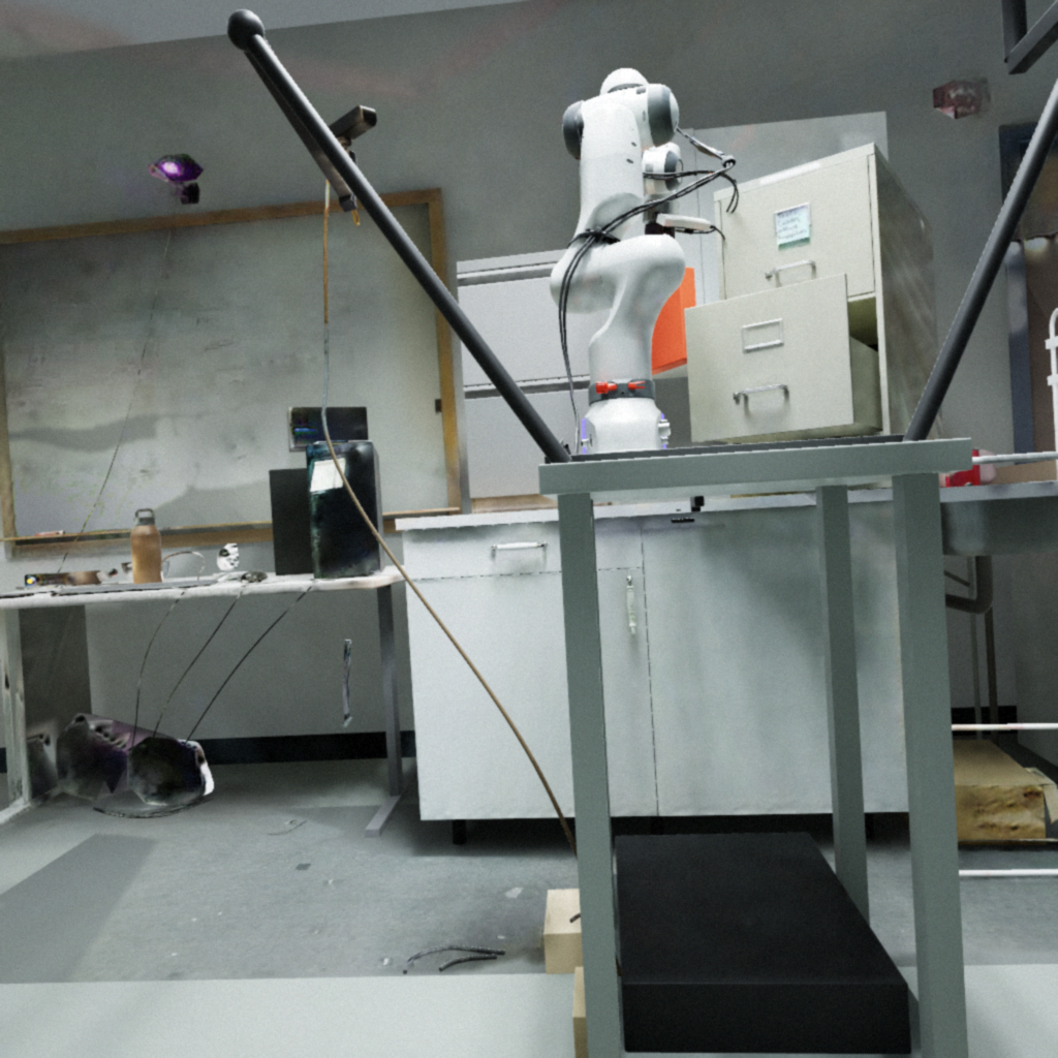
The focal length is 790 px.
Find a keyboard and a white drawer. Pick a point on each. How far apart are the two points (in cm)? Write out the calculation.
Keyboard: pixel (164, 587), depth: about 231.0 cm
White drawer: pixel (494, 558), depth: about 200.0 cm
Offset across the image: about 97.6 cm
Depth offset = 231.0 - 200.0 = 31.0 cm
Distance = sqrt(offset across the image^2 + depth offset^2) = sqrt(97.6^2 + 31.0^2) = 102.4 cm
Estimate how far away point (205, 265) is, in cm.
300.8
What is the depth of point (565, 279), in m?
1.38
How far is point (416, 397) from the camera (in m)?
2.96
